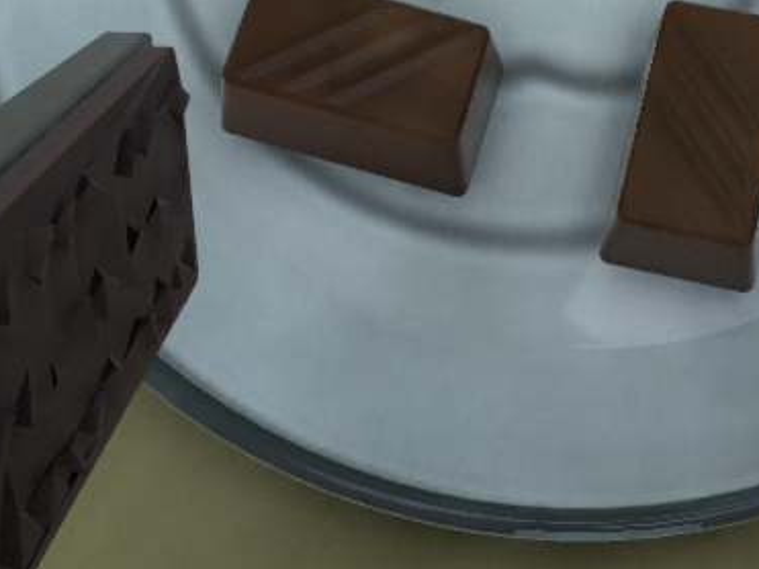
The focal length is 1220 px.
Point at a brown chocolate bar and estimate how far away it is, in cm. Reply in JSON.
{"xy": [393, 54], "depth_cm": 16.3}
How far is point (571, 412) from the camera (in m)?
0.167
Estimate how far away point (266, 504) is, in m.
0.173
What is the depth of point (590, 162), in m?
0.177
